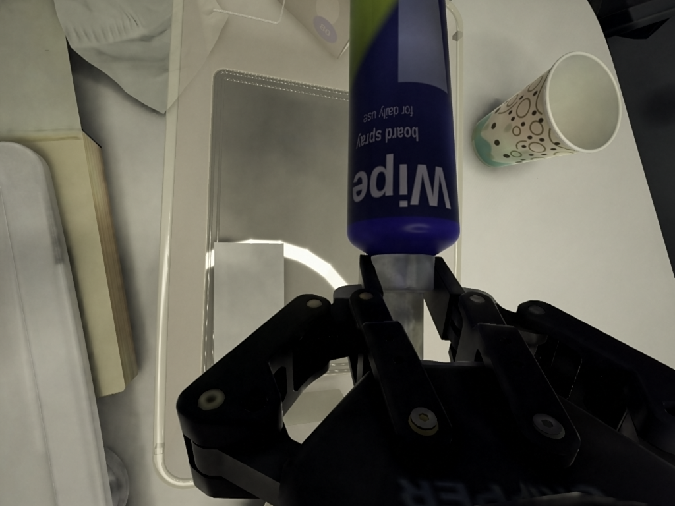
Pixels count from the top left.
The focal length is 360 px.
Question: Is distance camera to the blue spray bottle at (393, 115) smaller than 300 millimeters? Yes or no?
Answer: yes

Question: Work out whether the spot at (126, 101) or the spot at (5, 297) is the more distant one. Reply in plain English.
Answer: The spot at (126, 101), by depth.

Question: Measure how much further back the spot at (265, 252) is relative to the spot at (420, 228). Reply in plain English.
Answer: 190 millimeters farther.

